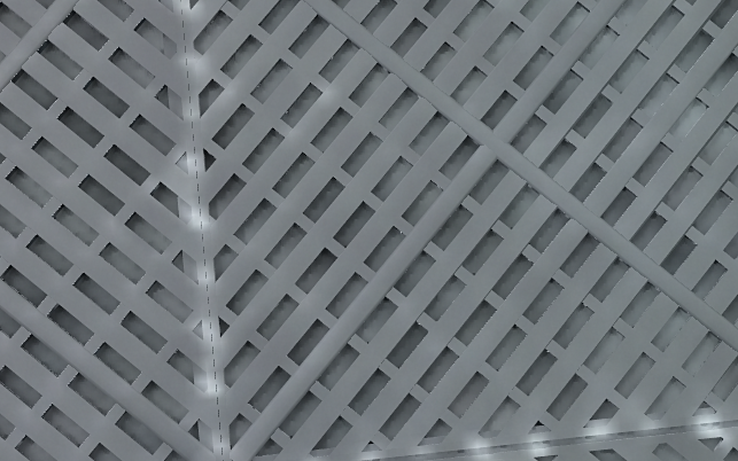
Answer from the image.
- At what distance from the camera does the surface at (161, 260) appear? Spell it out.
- Forty-one centimetres
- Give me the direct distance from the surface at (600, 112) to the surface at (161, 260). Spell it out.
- Sixteen centimetres
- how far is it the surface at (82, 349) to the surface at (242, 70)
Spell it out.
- Eleven centimetres
